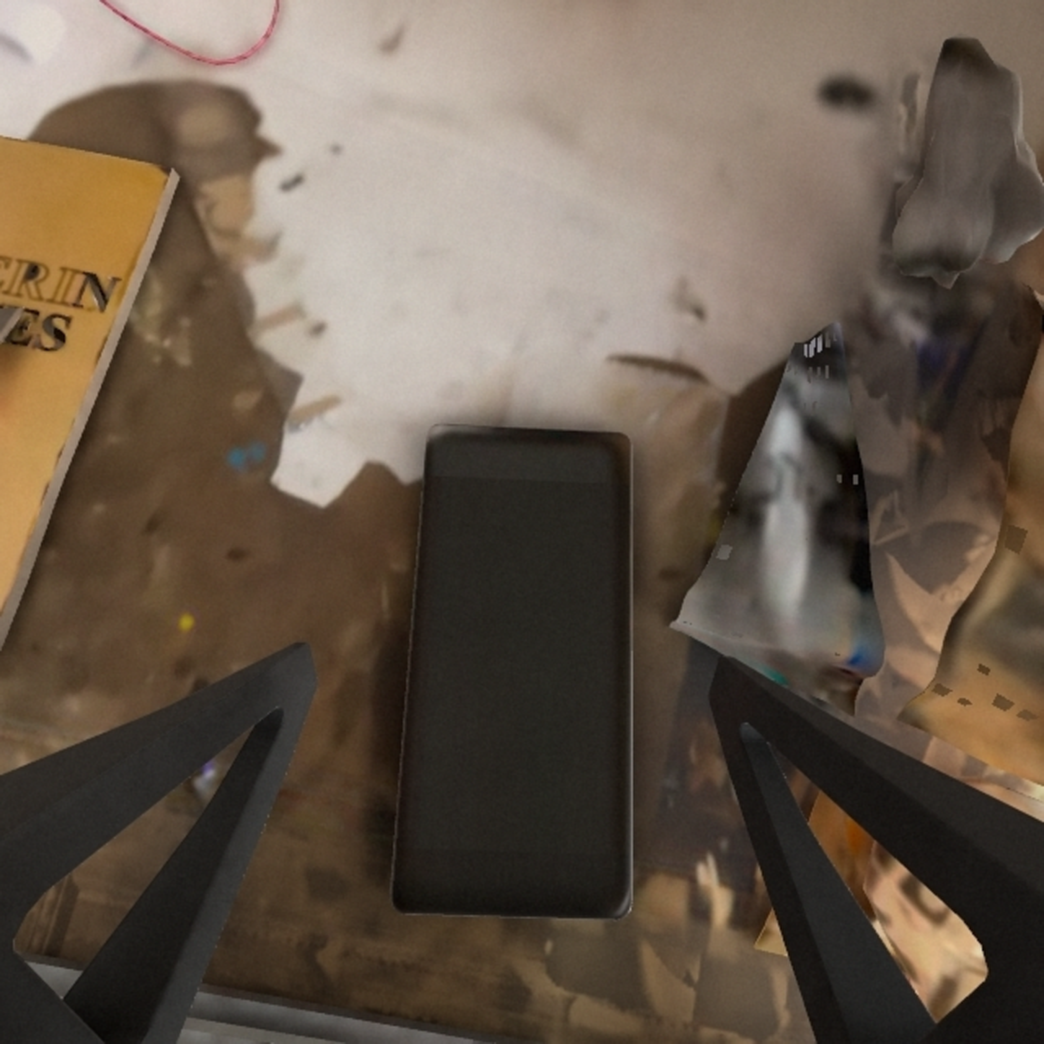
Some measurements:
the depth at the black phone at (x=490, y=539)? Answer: The camera is 157 mm from the black phone at (x=490, y=539).
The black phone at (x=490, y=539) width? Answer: 79 mm wide.
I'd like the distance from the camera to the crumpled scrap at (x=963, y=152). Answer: It's 164 mm away.
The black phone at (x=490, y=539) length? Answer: Somewhere around 165 mm.
